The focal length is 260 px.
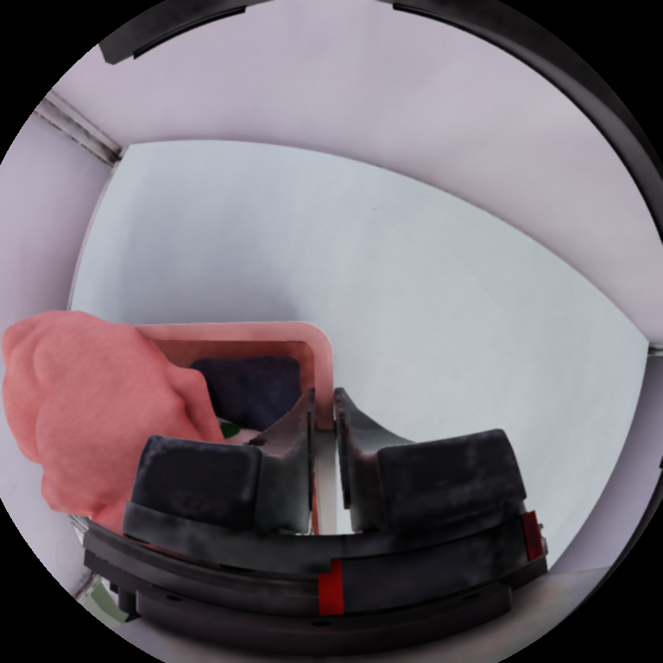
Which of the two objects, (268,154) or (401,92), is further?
(268,154)

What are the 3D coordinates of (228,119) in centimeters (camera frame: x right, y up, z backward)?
(-11.7, 24.0, -20.3)

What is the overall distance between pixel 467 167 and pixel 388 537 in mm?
283

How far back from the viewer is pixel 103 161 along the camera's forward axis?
0.236m

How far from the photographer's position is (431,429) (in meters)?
0.248

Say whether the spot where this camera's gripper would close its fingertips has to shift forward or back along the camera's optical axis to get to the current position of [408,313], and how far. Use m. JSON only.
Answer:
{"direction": "forward", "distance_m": 0.105}

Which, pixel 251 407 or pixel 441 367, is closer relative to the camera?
pixel 251 407

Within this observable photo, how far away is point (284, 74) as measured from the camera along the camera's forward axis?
5.26 inches

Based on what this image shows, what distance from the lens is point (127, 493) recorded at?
62 mm

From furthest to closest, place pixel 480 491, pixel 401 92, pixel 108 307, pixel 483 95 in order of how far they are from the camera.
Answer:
pixel 108 307 > pixel 401 92 > pixel 483 95 > pixel 480 491

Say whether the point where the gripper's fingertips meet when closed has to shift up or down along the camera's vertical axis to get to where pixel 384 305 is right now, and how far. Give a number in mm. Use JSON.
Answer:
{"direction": "up", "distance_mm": 56}

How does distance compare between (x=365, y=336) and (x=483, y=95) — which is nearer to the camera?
(x=483, y=95)

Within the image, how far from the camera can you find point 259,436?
7.4 cm

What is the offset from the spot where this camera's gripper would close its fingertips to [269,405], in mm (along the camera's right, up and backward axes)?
(-39, -22, -33)

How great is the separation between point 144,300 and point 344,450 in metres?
0.278

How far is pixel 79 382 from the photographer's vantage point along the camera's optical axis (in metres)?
0.068

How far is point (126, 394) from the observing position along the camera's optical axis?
0.275ft

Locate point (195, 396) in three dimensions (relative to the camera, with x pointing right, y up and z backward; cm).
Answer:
(-7.3, -3.5, -12.0)

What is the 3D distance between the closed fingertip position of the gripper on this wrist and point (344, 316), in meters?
0.114

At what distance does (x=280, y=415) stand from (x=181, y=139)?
1.245 feet

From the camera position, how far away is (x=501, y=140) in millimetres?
137

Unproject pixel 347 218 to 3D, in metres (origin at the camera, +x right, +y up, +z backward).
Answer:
(0.016, 0.113, -0.240)

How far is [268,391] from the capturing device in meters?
0.165

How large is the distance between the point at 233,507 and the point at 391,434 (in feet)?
0.191

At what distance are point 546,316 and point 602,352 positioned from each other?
0.179m

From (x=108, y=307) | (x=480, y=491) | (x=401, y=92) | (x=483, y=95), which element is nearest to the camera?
(x=480, y=491)

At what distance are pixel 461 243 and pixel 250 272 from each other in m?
0.224
